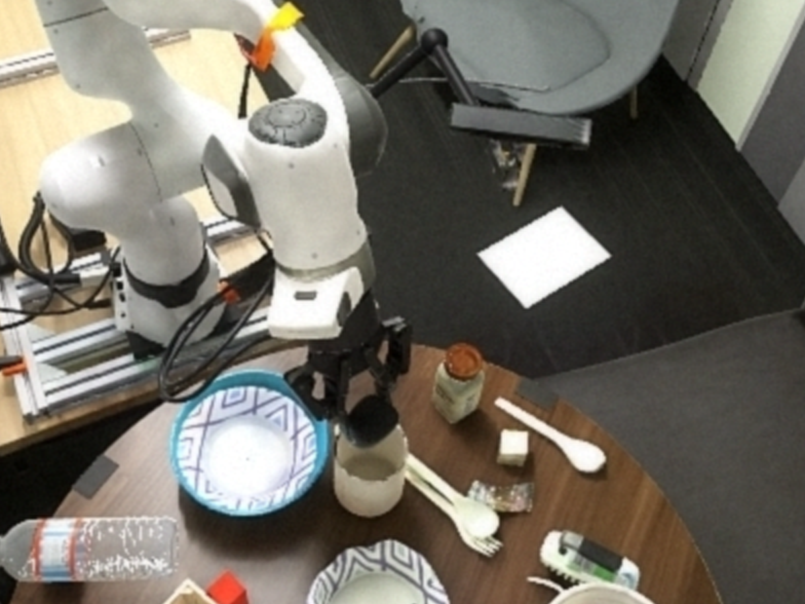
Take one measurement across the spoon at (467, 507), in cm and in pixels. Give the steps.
Actual span ≈ 10.9 cm
Edges: (424, 464), (492, 533)
Apparent span = √((492 − 424)² + (533 − 464)²) = 97 px
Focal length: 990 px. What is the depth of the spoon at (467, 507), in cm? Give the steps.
Depth = focal length × actual span ÷ apparent span = 990 × 10.9 ÷ 97 = 111.2 cm
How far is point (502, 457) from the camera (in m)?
1.15
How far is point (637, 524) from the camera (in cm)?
112.9
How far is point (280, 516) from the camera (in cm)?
111.7
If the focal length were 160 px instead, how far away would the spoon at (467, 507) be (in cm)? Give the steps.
Depth = focal length × actual span ÷ apparent span = 160 × 10.9 ÷ 97 = 18.0 cm
